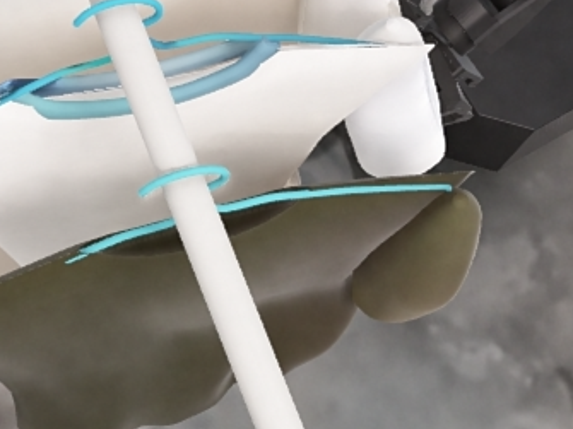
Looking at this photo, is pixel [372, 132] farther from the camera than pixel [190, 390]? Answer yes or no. No.
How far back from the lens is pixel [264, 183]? 0.926 meters.
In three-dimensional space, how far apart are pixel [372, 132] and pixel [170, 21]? 0.162 meters.
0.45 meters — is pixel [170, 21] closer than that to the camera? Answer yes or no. No.
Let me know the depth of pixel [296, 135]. 0.817 meters.
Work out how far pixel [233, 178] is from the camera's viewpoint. 0.876 meters.
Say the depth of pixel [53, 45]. 0.807 meters.
